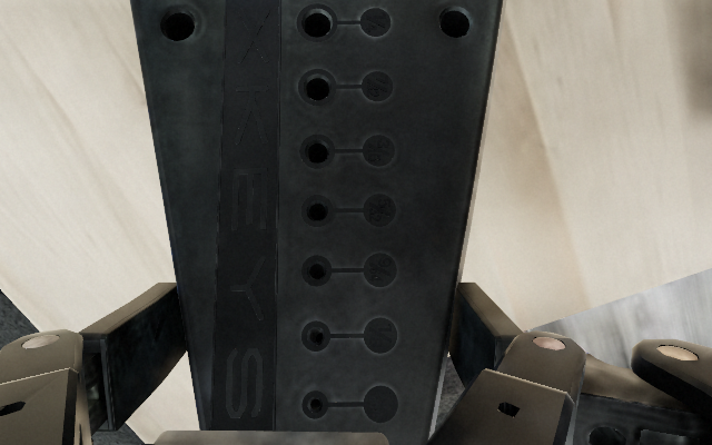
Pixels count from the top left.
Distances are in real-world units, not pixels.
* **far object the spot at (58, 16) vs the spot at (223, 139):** the spot at (58, 16)
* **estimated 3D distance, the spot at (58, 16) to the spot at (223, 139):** 6 in
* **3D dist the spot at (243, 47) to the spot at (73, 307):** 9 in
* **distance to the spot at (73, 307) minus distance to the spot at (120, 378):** 6 in
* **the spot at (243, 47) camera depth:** 4 in
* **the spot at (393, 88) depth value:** 4 in
